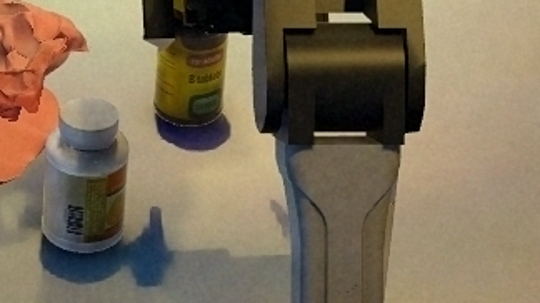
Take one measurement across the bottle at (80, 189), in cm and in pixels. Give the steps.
Physical size ≈ 5.6 cm
Edge pixels: (43, 188), (126, 192)
Size in pixels = √((126 - 43)² + (192 - 188)²) = 83 px
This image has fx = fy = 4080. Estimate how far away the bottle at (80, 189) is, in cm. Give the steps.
Depth = focal length × physical size / size in pixels = 4080 × 5.6 / 83 = 275.3 cm
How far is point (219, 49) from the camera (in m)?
2.85
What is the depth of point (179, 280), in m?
2.72
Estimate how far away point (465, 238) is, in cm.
278.2
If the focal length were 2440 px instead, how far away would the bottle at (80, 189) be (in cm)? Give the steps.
Depth = focal length × physical size / size in pixels = 2440 × 5.6 / 83 = 164.6 cm
